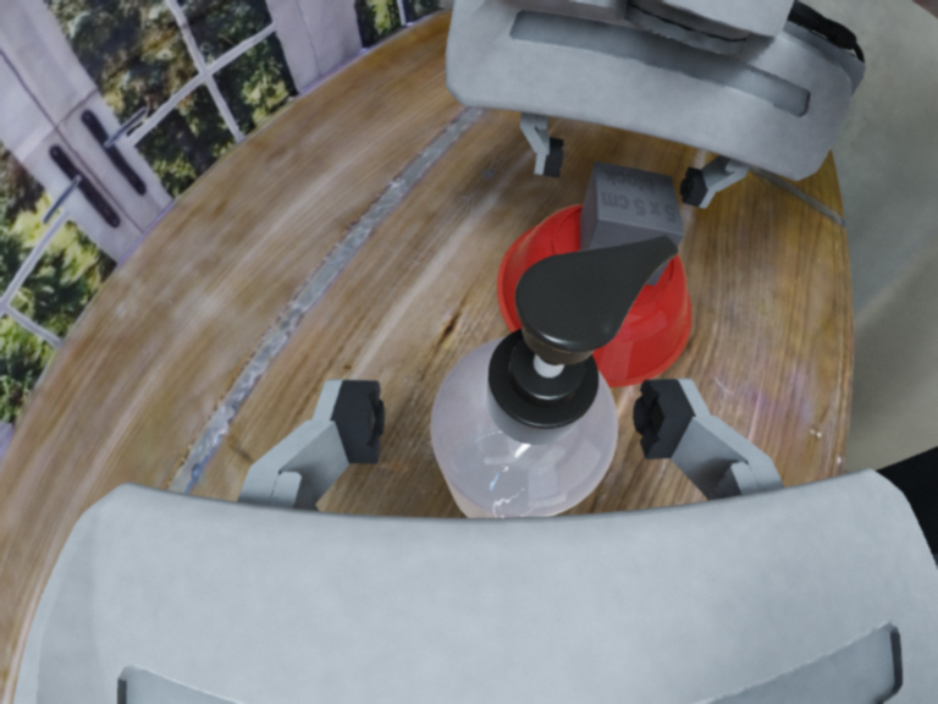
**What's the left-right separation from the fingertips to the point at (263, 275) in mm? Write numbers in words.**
Left by one hundred ninety-five millimetres.

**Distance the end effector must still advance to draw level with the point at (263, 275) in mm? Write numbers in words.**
Two hundred twenty-four millimetres.

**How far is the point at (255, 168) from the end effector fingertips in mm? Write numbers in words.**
Four hundred forty-eight millimetres.

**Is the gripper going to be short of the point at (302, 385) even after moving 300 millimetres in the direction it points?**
No.

